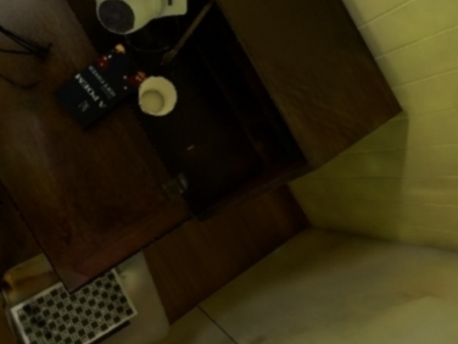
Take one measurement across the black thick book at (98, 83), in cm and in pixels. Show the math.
Actual size: about 11.3 cm
Edge pixels: (86, 68), (116, 106)
Apparent size = sqrt((116 - 86)^2 + (106 - 68)^2) = 48 px
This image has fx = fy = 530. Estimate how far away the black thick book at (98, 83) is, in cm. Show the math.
Depth = focal length * actual size / apparent size = 530 * 11.3 / 48 = 124.8 cm
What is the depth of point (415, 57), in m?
1.15
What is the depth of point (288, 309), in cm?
161.6
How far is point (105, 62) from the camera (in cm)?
123.3
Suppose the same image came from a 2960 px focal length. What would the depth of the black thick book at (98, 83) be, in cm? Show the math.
Depth = focal length * actual size / apparent size = 2960 * 11.3 / 48 = 696.8 cm
